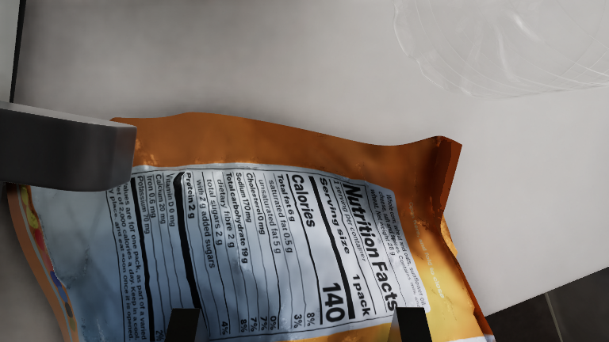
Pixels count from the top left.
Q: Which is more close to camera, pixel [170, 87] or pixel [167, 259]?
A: pixel [167, 259]
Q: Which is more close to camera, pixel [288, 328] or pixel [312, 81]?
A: pixel [288, 328]
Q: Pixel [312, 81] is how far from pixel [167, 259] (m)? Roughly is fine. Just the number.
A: 0.07
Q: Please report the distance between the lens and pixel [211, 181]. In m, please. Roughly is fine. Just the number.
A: 0.12
